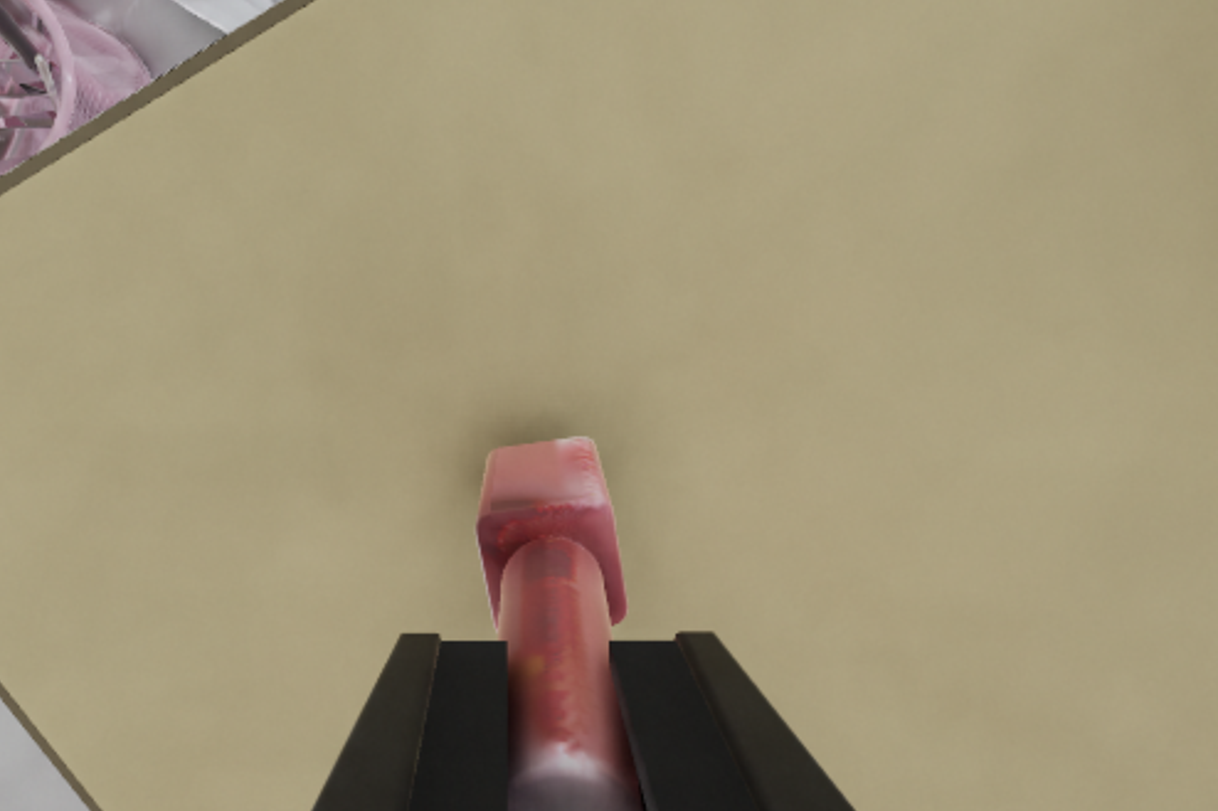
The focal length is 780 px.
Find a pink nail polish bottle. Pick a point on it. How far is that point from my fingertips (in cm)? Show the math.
Where the fingertips would meet: pixel (558, 742), depth ≈ 8.7 cm
Pink nail polish bottle: pixel (546, 472), depth ≈ 12.9 cm
Ahead = object depth − fingertip depth = 12.9 − 8.7 = 4.2 cm
Right of the fingertips ≈ 0.1 cm
Down from the fingertips ≈ -2.4 cm
Straight-line distance = √(ahead² + right² + down²) = √(4.2² + 0.1² + (-2.4)²) = 4.8 cm
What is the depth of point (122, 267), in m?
0.157
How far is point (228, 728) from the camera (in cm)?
17.6
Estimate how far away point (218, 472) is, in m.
0.165
